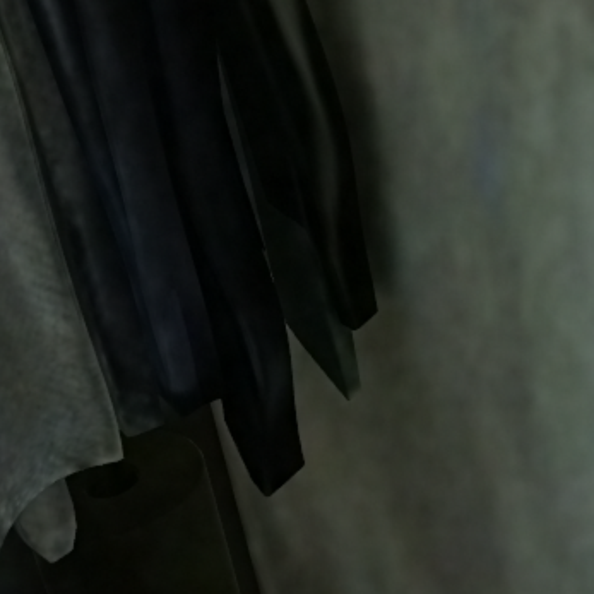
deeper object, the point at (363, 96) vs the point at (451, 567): point at (451, 567)
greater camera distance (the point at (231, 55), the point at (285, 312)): point at (285, 312)
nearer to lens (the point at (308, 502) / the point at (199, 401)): point at (199, 401)
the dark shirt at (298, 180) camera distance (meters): 0.525
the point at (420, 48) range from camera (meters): 0.457
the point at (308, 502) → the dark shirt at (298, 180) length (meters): 0.375
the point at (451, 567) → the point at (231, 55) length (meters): 0.221
